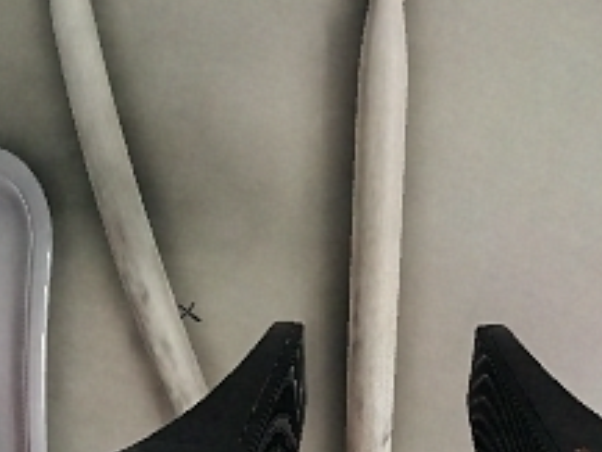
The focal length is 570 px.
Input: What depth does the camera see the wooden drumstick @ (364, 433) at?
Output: 0.166 m
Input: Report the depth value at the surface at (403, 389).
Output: 0.179 m
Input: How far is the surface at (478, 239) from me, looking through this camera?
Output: 0.174 m
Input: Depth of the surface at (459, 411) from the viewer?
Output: 0.178 m
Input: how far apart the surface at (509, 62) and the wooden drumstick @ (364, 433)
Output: 0.127 m
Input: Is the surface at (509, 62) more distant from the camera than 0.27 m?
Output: nope
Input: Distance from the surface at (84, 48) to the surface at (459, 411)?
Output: 0.173 m
